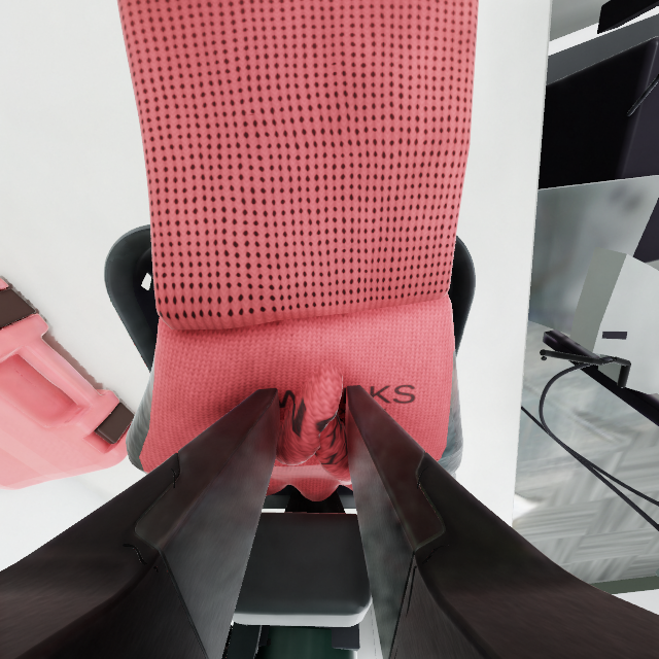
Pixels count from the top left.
| camera-to-spot at <42, 28> distance (cm) | 19.1 |
| camera range to the spot at <144, 649> (cm) | 2.9 |
| depth at the spot at <418, 149> (cm) | 6.1 |
